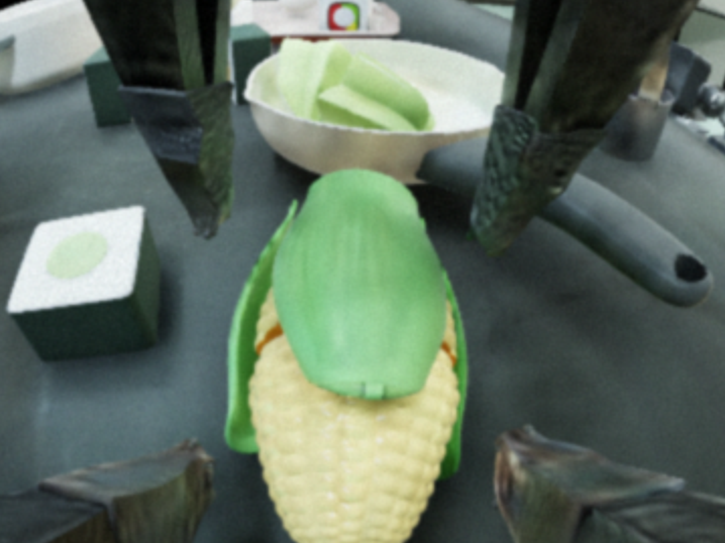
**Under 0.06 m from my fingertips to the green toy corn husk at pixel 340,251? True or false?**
True

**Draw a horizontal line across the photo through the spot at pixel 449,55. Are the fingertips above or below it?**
The fingertips appear below the spot at pixel 449,55 in the photo.

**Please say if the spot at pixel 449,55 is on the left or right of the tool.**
My answer: right.

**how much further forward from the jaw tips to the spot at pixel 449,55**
It's 178 mm.

